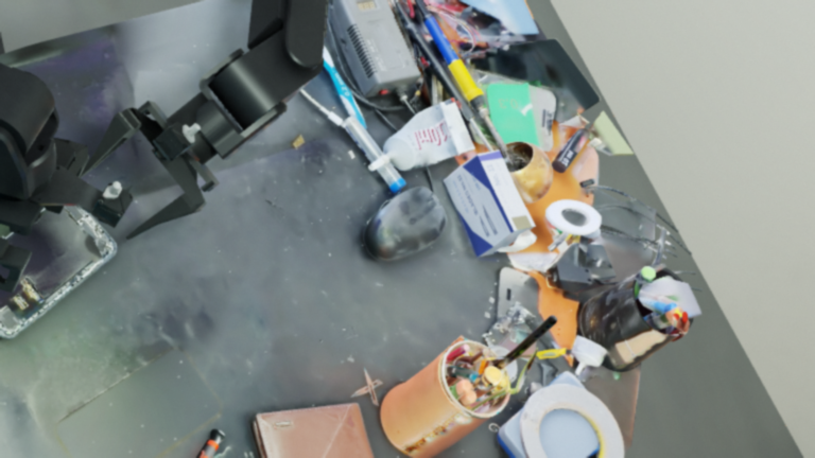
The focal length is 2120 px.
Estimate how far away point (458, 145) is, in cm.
230.8
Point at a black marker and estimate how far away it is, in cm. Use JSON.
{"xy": [566, 156], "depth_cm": 241.2}
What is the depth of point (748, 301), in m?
3.49
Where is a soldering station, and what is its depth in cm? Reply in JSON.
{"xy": [380, 42], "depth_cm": 231.6}
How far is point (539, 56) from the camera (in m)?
2.46
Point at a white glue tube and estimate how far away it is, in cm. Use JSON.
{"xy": [446, 140], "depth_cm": 233.6}
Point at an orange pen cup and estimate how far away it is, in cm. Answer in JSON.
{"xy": [445, 421], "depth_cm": 208.2}
